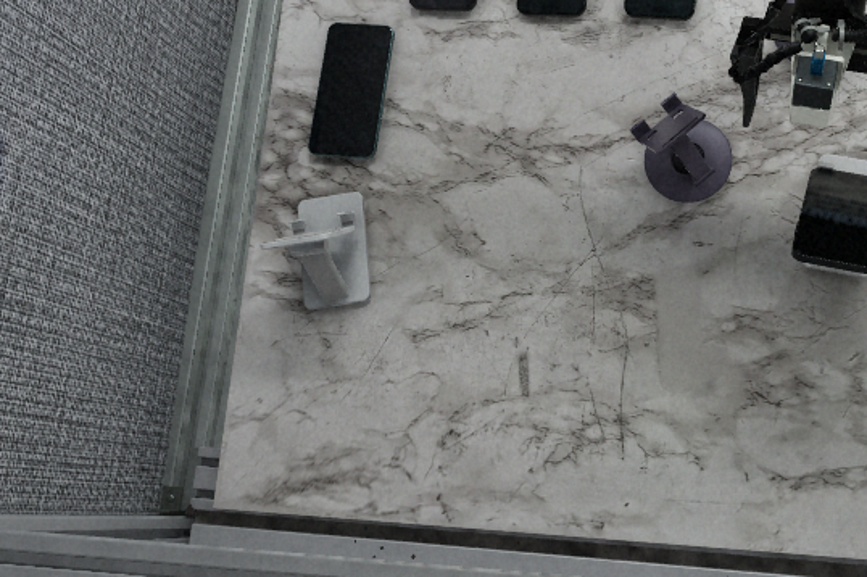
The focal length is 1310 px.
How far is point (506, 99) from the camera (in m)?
1.31
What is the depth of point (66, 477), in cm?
113.2
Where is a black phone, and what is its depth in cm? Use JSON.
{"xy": [824, 221], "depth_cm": 110.9}
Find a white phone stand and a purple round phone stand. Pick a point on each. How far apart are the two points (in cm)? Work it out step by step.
White phone stand: at (318, 244), depth ≈ 121.5 cm
Purple round phone stand: at (701, 147), depth ≈ 126.6 cm
Offset in the image plane ≈ 37.0 cm
Depth offset = 126.6 − 121.5 = 5.1 cm
Distance = √(offset in the image plane² + depth offset²) = √(37.0² + 5.1²) = 37.3 cm
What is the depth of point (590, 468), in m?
1.21
